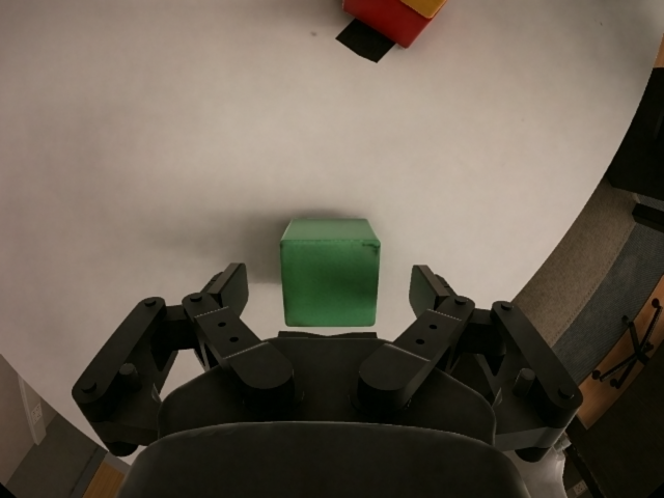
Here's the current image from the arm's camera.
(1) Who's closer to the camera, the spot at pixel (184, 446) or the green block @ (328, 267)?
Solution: spot at pixel (184, 446)
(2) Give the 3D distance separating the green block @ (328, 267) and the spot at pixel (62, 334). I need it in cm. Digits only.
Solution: 30.7
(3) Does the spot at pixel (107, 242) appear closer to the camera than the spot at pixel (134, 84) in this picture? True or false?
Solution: false
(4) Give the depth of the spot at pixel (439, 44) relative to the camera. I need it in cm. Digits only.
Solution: 14.3
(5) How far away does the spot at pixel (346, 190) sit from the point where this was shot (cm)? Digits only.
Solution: 17.4
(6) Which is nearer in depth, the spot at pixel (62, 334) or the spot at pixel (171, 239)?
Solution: spot at pixel (171, 239)
